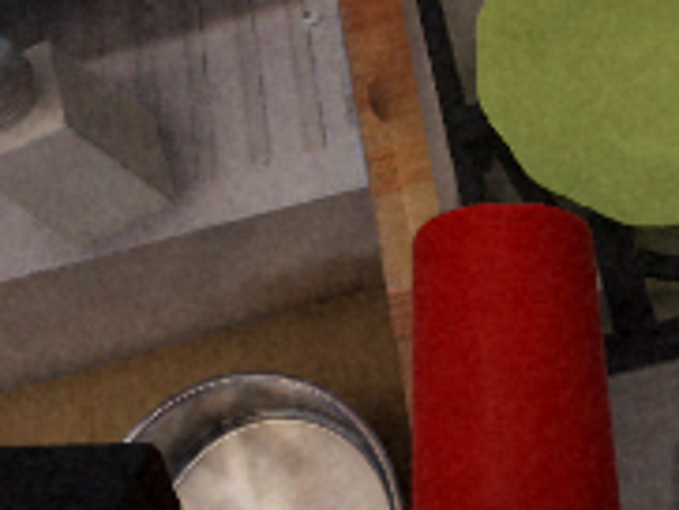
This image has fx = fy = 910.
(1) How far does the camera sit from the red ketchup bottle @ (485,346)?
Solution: 14.9 cm.
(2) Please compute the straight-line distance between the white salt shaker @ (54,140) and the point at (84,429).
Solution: 17.1 cm.
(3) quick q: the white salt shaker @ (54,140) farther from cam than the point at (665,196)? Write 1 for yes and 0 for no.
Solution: 1
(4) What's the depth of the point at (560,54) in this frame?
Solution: 22.8 cm.
